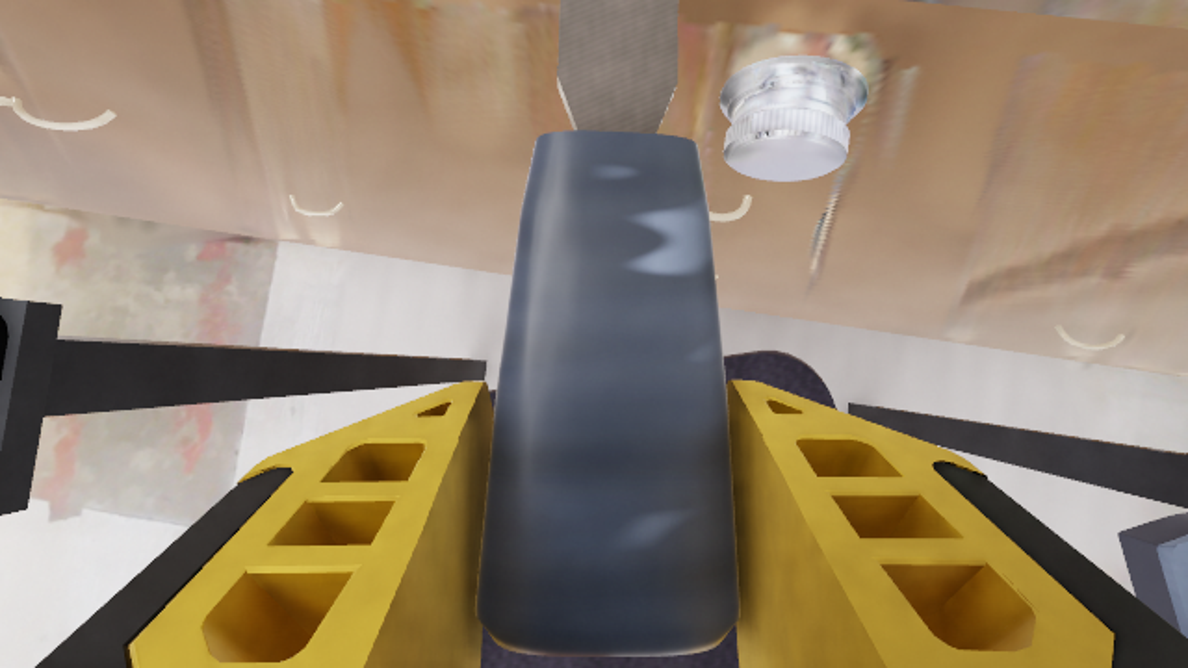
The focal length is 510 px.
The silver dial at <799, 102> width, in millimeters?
59 mm.

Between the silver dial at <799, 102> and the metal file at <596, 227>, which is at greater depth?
The silver dial.

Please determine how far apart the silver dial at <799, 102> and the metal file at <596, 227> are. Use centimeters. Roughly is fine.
22 cm.

